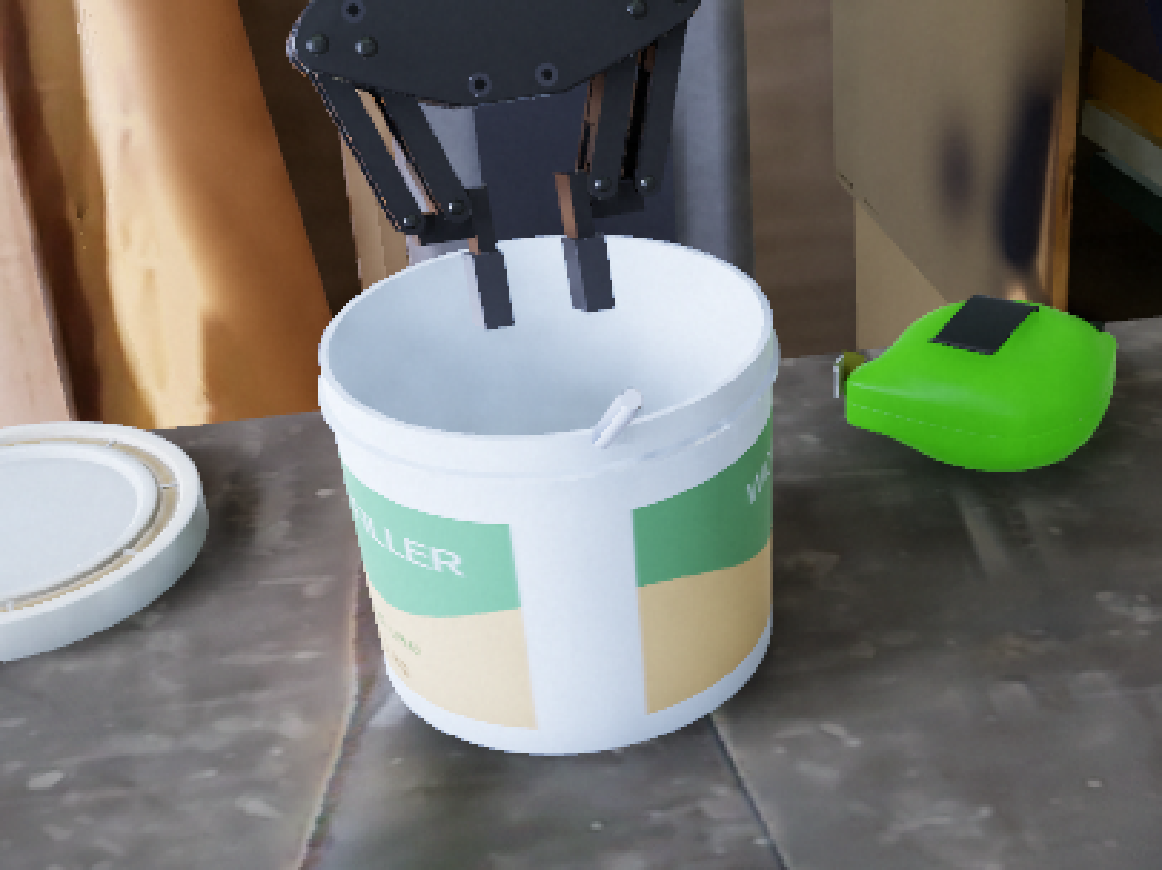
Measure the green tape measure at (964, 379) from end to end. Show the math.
True span ≈ 8.2 cm
Endpoints: (838, 360), (1110, 402)
Span in the image = sqrt((1110 - 838)^2 + (402 - 360)^2) = 275 px
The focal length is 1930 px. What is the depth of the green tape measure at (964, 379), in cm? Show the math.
Distance = focal length * true span / span in the image = 1930 * 8.2 / 275 = 57.5 cm
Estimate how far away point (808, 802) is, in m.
0.447
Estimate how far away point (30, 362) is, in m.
1.346
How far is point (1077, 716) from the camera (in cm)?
46.9
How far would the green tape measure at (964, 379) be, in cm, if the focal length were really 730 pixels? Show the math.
Distance = focal length * true span / span in the image = 730 * 8.2 / 275 = 21.8 cm
